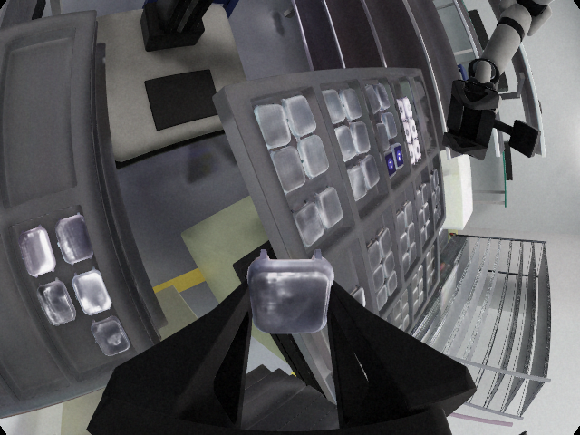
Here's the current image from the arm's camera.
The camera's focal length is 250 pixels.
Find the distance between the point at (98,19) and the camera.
About 37 cm.
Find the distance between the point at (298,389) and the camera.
About 27 cm.
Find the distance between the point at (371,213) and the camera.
About 34 cm.
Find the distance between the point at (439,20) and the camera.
About 78 cm.
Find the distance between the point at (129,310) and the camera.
About 21 cm.
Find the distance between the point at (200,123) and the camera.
About 62 cm.
